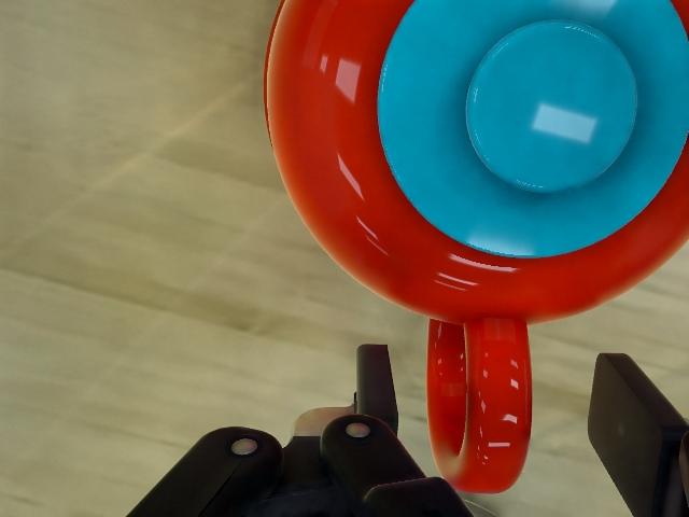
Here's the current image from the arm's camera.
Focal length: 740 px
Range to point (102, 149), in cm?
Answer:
Depth: 22.3 cm.
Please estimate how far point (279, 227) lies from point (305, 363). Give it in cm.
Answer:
Somewhere around 4.6 cm.
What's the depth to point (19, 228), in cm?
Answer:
About 22.9 cm from the camera.
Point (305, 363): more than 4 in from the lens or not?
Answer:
Yes
